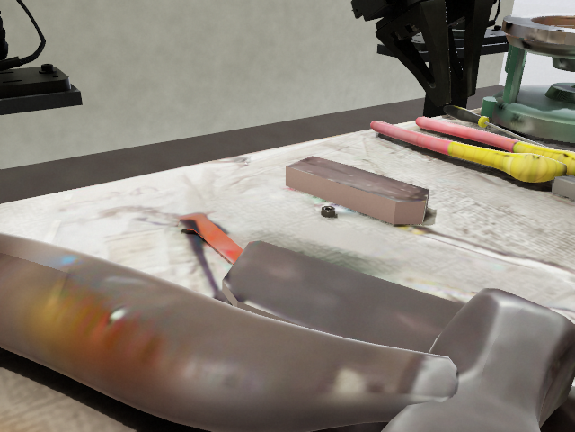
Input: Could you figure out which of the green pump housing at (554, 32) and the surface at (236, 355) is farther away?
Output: The green pump housing at (554, 32).
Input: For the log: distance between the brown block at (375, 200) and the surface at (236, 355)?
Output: About 0.152 meters.
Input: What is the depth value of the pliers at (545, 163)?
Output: About 0.296 meters.
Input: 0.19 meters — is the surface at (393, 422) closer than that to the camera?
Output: Yes.
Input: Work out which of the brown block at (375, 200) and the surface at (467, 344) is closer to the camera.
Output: The surface at (467, 344).
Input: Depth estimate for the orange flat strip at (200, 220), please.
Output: About 0.260 meters.
